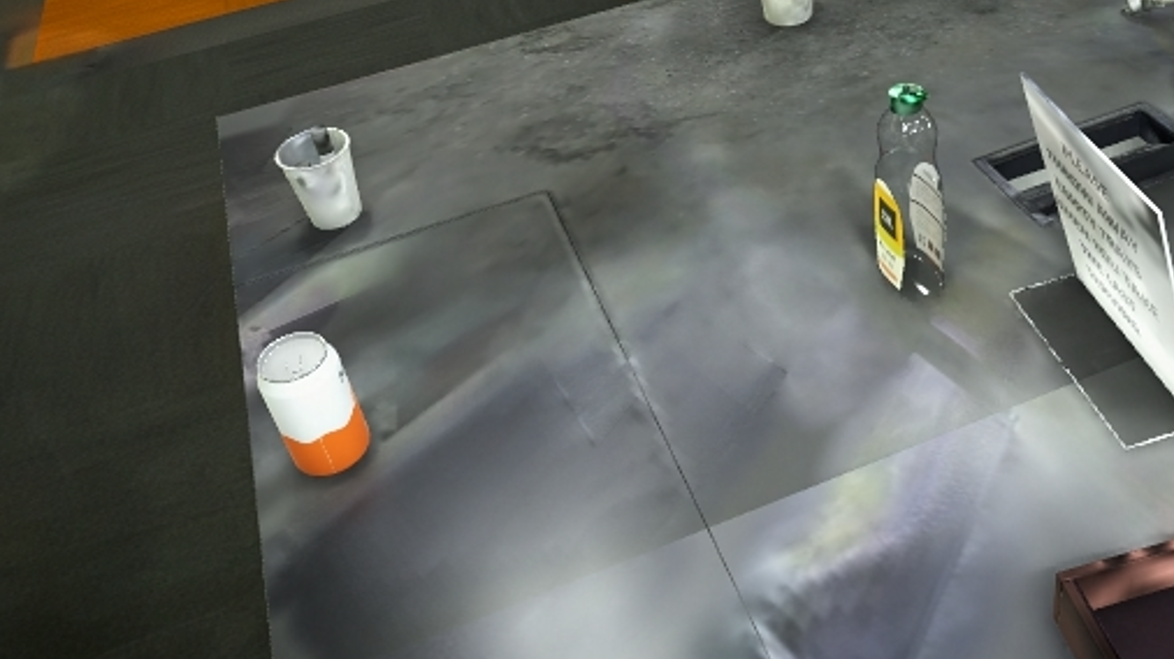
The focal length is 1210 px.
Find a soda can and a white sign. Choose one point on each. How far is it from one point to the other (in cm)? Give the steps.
Soda can: pixel (325, 430), depth ≈ 103.1 cm
White sign: pixel (1121, 365), depth ≈ 106.6 cm
Gap in the image plane ≈ 69.3 cm
Depth gap = 106.6 - 103.1 = 3.5 cm
Straight-line distance = sqrt(gap in the image plane^2 + depth gap^2) = sqrt(69.3^2 + 3.5^2) = 69.4 cm
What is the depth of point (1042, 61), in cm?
148.4
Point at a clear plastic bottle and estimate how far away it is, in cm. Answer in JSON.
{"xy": [903, 196], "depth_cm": 109.1}
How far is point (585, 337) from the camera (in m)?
1.174
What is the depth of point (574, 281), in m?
1.243
